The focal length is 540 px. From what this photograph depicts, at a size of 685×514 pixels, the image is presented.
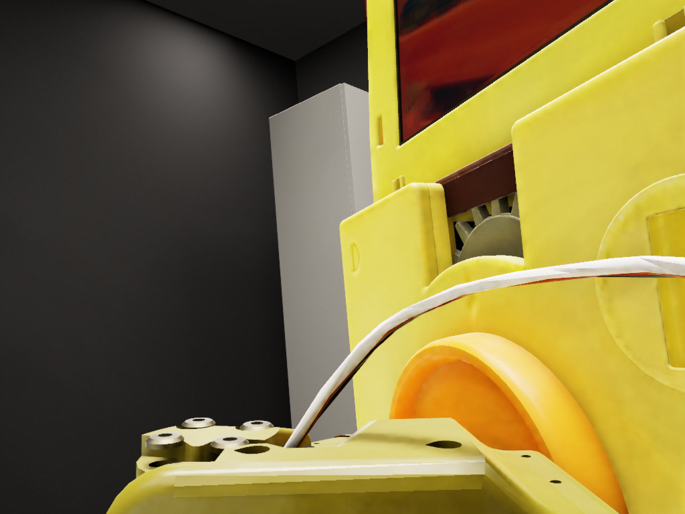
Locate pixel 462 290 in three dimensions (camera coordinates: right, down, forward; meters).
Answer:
(0.015, 0.004, 0.068)

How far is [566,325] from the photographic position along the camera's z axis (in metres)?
0.125

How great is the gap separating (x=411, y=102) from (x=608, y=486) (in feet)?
0.534

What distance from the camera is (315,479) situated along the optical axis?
2.46 inches

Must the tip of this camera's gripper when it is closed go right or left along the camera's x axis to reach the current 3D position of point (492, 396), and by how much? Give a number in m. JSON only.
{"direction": "right", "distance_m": 0.044}

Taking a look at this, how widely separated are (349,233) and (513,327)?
0.367ft

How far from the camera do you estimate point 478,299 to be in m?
0.155

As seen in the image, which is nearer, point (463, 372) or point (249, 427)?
point (249, 427)

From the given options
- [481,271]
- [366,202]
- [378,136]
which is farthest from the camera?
[366,202]

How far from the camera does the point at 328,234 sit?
2128mm

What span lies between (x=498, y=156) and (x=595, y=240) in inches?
2.30

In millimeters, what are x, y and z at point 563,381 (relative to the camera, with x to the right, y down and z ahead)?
(52, 29, 126)

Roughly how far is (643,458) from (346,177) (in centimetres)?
199.6

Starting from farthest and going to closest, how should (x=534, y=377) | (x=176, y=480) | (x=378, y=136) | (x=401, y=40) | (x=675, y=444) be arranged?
(x=378, y=136), (x=401, y=40), (x=534, y=377), (x=675, y=444), (x=176, y=480)

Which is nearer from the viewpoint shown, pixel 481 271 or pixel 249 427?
pixel 249 427

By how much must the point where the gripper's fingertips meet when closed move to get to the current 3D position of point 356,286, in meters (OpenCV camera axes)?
(0.011, -0.043, 0.077)

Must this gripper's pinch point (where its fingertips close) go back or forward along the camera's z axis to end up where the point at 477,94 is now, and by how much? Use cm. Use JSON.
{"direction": "forward", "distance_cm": 2.3}

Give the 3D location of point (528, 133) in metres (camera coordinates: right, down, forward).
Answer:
(0.046, -0.031, 0.134)

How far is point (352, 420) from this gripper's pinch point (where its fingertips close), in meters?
1.939

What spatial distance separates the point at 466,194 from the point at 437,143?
0.109 ft

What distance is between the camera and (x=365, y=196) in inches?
82.54

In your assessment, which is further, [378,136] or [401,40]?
[378,136]

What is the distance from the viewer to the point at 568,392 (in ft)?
0.408

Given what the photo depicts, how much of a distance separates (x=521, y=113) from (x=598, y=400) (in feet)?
0.284

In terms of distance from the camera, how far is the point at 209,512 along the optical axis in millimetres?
62

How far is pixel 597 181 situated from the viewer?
11.5cm

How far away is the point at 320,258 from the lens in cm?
215.6
